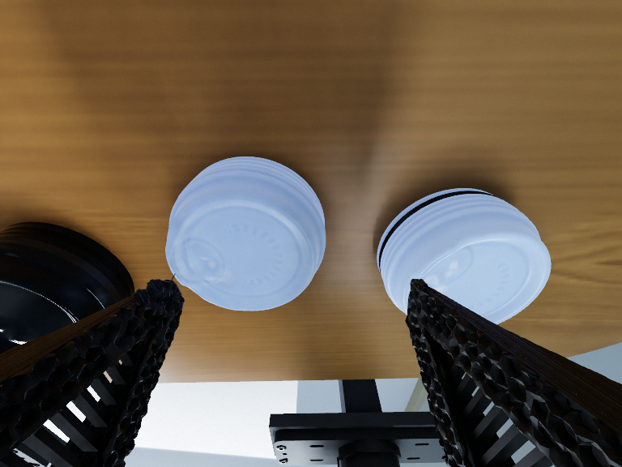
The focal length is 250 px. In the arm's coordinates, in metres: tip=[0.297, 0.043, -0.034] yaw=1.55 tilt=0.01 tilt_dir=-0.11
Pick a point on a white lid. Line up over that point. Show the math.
White lid: pixel (426, 207)
Spot straight below the gripper: (296, 253)
Error right in the image ~ 0.067 m
Error up in the image ~ 0.017 m
Image right, in the arm's axes = (cos(yaw), sin(yaw)) = (cos(1.55), sin(1.55)) = (0.021, 1.000)
Image up, in the arm's axes = (-sin(yaw), cos(yaw)) = (-1.000, 0.021)
Move = error right * image right + error up * image up = 0.067 * (0.021, 1.000) + 0.017 * (-1.000, 0.021) = (-0.016, 0.067) m
Goal = tip + move = (0.297, 0.043) + (-0.016, 0.067) = (0.281, 0.110) m
Length of the move = sqrt((-0.016)**2 + 0.067**2) = 0.069 m
Lined up before the move (within 0.02 m)? 0.069 >= 0.02, so no
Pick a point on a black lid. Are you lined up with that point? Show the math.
Black lid: pixel (10, 239)
Spot straight below the gripper: (296, 253)
Error right in the image ~ -0.151 m
Error up in the image ~ -0.002 m
Image right, in the arm's axes = (cos(yaw), sin(yaw)) = (cos(1.55), sin(1.55)) = (0.021, 1.000)
Image up, in the arm's axes = (-sin(yaw), cos(yaw)) = (-1.000, 0.021)
Move = error right * image right + error up * image up = -0.151 * (0.021, 1.000) + (-0.002) * (-1.000, 0.021) = (-0.001, -0.151) m
Goal = tip + move = (0.297, 0.043) + (-0.001, -0.151) = (0.296, -0.108) m
Length of the move = sqrt((-0.001)**2 + (-0.151)**2) = 0.151 m
Lined up (within 0.02 m)? 0.151 >= 0.02, so no
